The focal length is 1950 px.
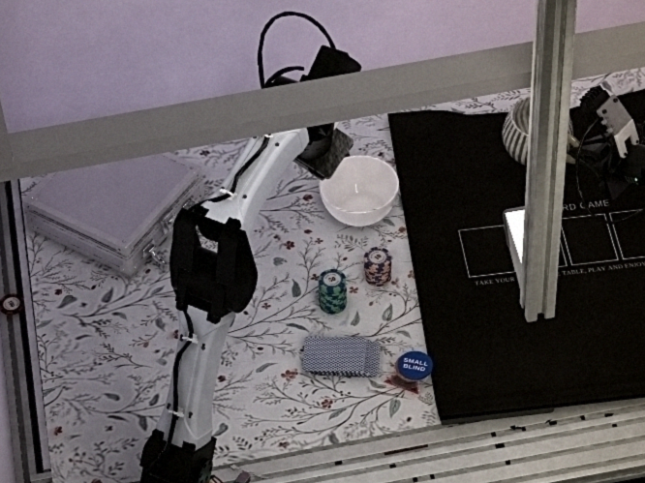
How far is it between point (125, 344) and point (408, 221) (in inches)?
18.74

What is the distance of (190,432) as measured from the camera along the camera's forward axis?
2.494 m

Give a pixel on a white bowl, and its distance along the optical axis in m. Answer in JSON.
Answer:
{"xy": [355, 190], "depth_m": 3.025}

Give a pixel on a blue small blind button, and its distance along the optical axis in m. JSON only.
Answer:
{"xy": [419, 368], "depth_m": 2.754}

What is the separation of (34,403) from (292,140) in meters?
0.657

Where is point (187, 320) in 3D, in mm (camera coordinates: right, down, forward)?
(-170, 100, 2449)

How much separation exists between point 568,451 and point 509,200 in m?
0.479

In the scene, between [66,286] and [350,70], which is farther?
[66,286]

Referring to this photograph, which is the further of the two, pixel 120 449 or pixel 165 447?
pixel 120 449

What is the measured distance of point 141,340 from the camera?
112.34 inches

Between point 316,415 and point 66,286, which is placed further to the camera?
point 66,286

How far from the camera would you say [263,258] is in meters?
2.949

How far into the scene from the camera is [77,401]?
2783 mm

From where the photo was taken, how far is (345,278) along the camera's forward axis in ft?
9.321

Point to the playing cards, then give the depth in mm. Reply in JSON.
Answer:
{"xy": [340, 355], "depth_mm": 2803}

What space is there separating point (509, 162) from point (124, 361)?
2.274ft

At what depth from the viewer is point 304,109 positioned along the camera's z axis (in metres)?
1.781

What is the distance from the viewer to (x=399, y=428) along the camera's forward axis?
107.39 inches

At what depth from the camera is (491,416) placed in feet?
8.960

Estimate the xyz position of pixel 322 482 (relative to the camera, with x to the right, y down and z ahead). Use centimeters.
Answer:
(-0.1, 32.8, 265.3)
